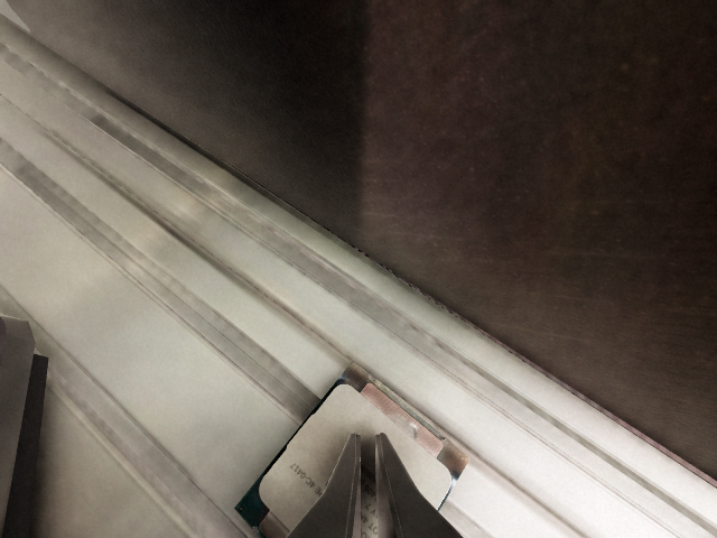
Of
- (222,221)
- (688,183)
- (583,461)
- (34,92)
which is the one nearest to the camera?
(688,183)

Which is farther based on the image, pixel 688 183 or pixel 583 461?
pixel 583 461

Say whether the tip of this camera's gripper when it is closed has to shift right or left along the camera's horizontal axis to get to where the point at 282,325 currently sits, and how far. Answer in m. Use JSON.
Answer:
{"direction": "left", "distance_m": 0.029}

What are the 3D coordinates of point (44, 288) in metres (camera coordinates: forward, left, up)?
(0.129, 0.117, -0.007)

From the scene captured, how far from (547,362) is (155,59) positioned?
0.16 meters

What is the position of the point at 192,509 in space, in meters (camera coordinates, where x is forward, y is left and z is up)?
(0.110, 0.052, -0.076)

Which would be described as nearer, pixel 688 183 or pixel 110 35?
pixel 688 183

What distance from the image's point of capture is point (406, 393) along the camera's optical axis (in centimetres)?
11.3

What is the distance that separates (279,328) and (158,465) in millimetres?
59

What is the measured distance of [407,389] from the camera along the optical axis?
0.374ft

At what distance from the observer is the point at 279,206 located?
0.14 m

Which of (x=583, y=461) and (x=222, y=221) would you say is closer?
(x=583, y=461)

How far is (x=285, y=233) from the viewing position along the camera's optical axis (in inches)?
5.53

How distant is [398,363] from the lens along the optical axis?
0.12 m

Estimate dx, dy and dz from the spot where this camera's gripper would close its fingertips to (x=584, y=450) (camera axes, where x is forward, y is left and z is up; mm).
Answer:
(19, -73, -8)

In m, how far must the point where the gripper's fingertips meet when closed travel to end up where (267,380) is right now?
0.05

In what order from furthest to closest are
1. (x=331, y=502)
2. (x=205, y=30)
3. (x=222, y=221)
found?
1. (x=222, y=221)
2. (x=205, y=30)
3. (x=331, y=502)

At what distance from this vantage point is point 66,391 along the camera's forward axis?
116 millimetres

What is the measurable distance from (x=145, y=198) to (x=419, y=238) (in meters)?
0.12

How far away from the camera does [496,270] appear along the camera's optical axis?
0.286 ft

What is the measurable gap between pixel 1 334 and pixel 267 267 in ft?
0.25

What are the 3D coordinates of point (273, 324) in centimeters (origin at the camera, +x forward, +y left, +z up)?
(12.3, 3.0, -2.0)

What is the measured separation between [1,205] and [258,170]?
112 millimetres

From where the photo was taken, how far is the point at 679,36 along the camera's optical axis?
0.121 feet

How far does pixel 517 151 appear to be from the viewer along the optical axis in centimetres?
5.9

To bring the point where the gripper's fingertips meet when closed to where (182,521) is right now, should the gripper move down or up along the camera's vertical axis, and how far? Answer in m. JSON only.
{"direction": "down", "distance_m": 0.019}

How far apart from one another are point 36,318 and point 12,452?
0.05 m
